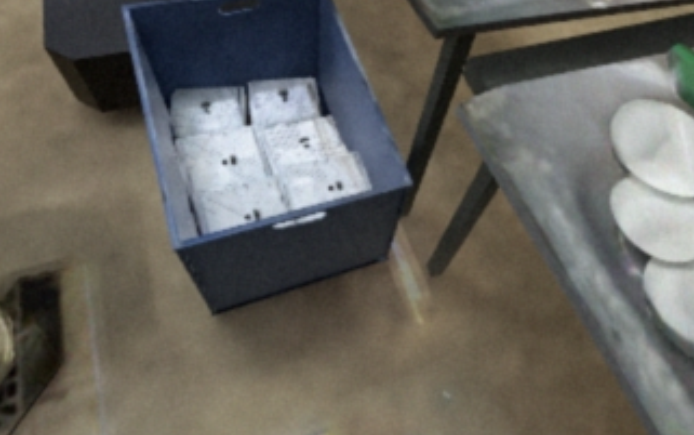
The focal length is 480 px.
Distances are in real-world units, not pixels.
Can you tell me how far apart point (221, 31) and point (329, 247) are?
64.5 centimetres

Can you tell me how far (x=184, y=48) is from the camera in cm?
126.1

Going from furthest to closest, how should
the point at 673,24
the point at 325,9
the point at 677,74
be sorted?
the point at 325,9 → the point at 673,24 → the point at 677,74

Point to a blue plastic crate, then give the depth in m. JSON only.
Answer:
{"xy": [258, 42], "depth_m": 1.319}

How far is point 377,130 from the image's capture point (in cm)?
104.7

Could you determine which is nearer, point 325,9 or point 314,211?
point 314,211

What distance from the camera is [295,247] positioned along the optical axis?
1.041m

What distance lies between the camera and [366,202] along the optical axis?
963 millimetres

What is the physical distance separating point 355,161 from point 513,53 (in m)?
0.506

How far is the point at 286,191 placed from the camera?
1.150 metres

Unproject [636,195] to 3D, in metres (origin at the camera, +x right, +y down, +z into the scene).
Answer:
(0.371, -0.027, 0.583)

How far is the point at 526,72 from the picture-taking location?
2.461 feet

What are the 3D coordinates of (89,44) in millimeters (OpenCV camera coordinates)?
(-659, -449, 1251)

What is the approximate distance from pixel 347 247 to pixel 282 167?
25.2cm

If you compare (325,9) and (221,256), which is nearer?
(221,256)

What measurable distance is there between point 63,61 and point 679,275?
1.403 m

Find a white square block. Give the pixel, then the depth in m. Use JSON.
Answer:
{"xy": [241, 152], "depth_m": 1.210}

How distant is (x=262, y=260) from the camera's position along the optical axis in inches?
41.13

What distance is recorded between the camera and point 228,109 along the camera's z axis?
135.3 centimetres
